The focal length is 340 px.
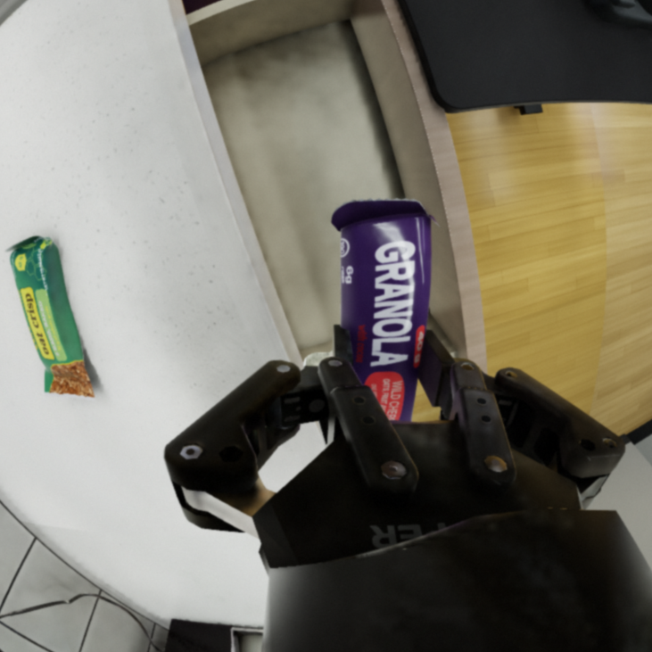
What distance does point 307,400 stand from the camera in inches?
4.59

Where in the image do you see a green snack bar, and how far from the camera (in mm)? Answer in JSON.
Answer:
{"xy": [31, 269], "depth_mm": 173}

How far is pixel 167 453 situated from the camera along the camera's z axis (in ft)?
0.242

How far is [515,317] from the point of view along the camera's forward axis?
1167mm

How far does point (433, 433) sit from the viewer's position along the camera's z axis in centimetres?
9.2

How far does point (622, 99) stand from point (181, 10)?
1.123ft

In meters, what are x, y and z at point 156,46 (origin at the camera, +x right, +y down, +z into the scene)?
(-0.104, -0.168, 0.140)

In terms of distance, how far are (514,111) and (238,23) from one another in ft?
3.436

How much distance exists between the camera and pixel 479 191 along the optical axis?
976 mm

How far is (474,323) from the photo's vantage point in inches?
10.51

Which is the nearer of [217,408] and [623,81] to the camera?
[217,408]

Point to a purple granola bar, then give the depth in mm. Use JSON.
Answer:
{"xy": [397, 320], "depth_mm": 148}

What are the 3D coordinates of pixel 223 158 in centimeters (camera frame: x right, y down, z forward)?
(-6.5, -10.6, 19.2)

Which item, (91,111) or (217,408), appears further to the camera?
(91,111)

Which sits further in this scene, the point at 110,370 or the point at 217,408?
the point at 110,370

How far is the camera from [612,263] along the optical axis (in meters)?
1.068

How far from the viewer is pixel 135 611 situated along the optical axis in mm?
527

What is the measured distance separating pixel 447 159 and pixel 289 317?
0.248 metres

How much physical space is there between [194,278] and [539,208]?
3.960 feet
